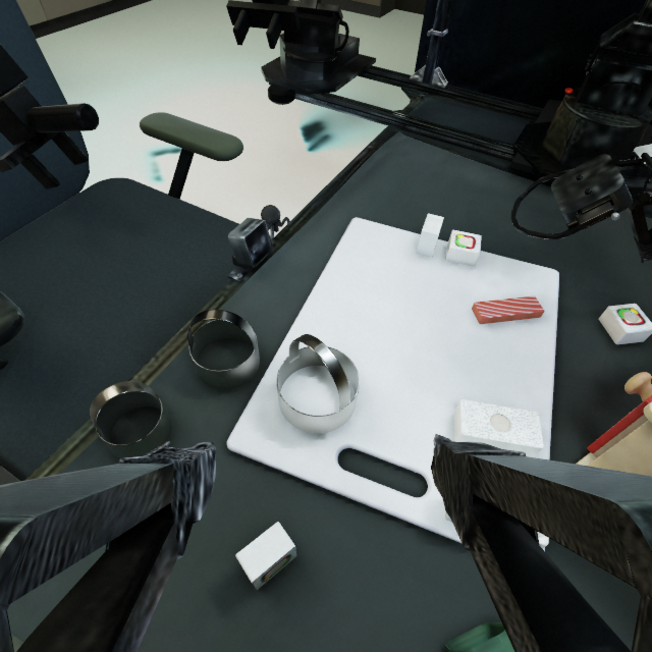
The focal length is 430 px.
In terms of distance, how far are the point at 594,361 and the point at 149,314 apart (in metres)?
0.623

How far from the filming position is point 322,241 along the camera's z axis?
57.0 cm

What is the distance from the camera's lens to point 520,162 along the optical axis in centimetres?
67.3

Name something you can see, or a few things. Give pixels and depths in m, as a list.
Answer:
- salmon slice [512,312]: 0.476 m
- small biscuit cutter [110,404]: 0.381 m
- white sushi slice [629,324]: 0.466 m
- large biscuit cutter [294,361]: 0.416 m

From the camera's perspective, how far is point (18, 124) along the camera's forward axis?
0.439m

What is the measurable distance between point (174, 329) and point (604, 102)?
2.371 ft

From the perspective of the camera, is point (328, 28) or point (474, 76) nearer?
point (328, 28)

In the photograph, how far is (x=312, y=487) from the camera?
0.367 m

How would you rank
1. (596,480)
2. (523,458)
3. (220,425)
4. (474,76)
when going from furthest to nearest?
1. (474,76)
2. (220,425)
3. (523,458)
4. (596,480)

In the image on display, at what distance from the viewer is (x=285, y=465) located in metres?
0.372

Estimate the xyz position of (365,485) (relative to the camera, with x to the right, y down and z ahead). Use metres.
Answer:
(0.033, 0.134, 0.363)

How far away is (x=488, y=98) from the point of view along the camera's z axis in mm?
823

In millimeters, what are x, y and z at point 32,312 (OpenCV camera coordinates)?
(-471, -22, 690)

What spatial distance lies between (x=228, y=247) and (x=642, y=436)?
0.684 m

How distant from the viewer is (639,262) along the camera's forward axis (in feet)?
1.854

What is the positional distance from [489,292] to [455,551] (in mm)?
292

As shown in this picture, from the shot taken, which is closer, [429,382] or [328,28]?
[429,382]

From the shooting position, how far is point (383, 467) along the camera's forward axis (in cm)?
38.1
